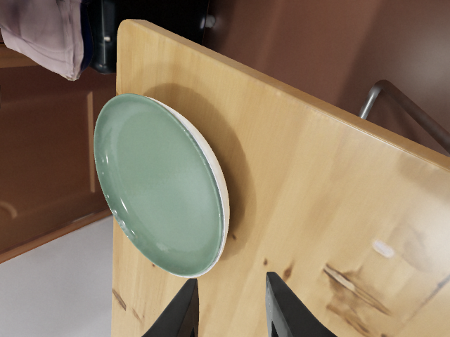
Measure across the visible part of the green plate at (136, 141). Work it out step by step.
Real size ~ 18.0 cm
Edge pixels: (114, 96), (202, 272)
Apparent size = sqrt((202 - 114)**2 + (272 - 96)**2) = 197 px
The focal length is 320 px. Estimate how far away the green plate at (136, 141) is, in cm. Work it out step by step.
Depth = focal length * real size / apparent size = 320 * 18.0 / 197 = 29.2 cm
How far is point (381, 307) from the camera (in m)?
0.215
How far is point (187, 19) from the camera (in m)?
0.976
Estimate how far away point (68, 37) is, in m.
0.758
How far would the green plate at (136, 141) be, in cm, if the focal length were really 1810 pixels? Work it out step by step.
Depth = focal length * real size / apparent size = 1810 * 18.0 / 197 = 165.4 cm
